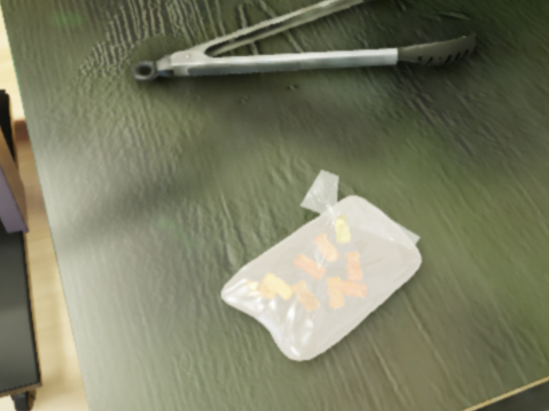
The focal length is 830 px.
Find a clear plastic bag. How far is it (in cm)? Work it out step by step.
Pixel: (273, 287)
Opposite edges: (285, 239), (371, 311)
Span in pixels = √((371 - 285)² + (311 - 239)²) = 112 px
Actual span ≈ 9.3 cm
Depth = focal length × actual span / span in pixels = 830 × 9.3 / 112 = 68.9 cm
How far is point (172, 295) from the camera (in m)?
0.650
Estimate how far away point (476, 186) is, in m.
0.746
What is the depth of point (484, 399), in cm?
62.8
